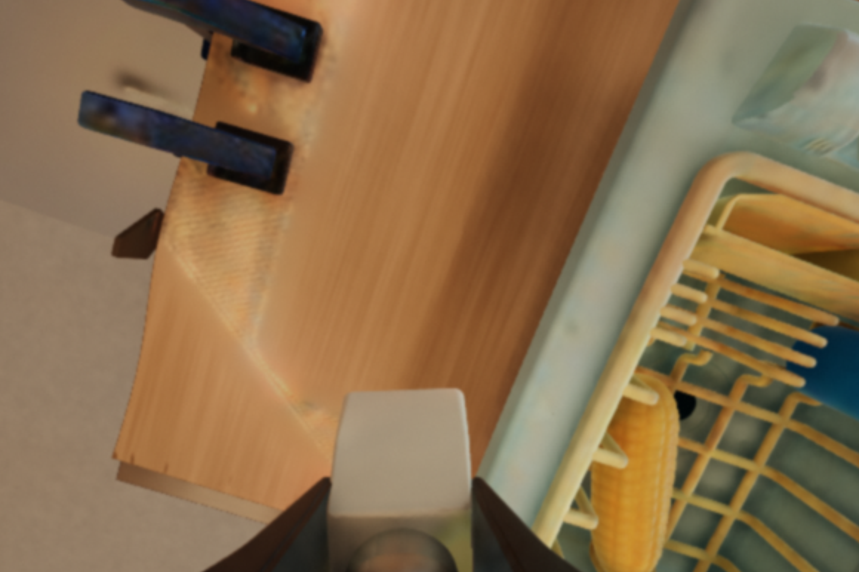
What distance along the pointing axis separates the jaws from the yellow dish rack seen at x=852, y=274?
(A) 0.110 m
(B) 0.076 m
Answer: (B) 0.076 m
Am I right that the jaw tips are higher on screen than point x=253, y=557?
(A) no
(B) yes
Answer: (B) yes
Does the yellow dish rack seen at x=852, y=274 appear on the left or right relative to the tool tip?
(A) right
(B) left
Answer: (A) right
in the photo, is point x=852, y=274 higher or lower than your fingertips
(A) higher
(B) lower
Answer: (A) higher
